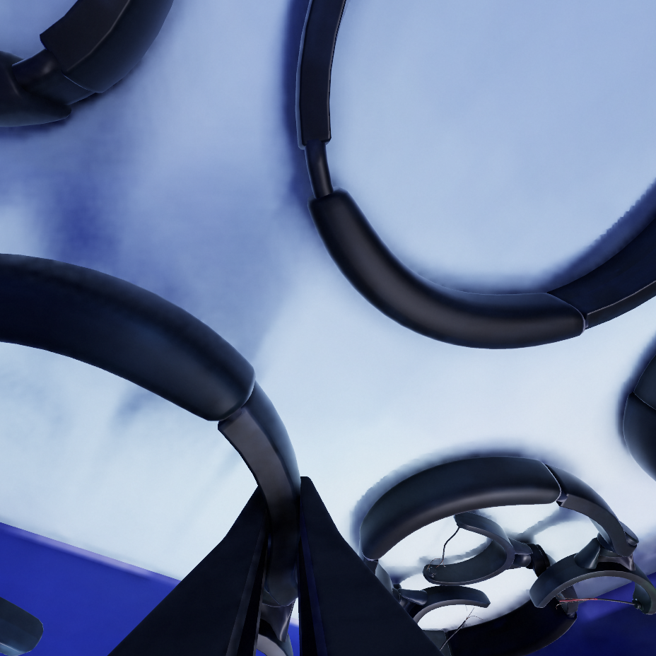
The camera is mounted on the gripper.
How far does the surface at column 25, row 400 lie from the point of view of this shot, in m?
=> 0.166
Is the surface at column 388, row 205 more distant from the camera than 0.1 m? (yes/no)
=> Yes
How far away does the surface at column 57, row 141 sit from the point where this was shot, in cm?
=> 12.7
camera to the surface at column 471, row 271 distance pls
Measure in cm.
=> 16.1
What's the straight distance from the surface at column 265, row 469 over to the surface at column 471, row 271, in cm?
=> 12.5
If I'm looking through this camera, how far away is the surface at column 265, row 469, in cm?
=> 8.3
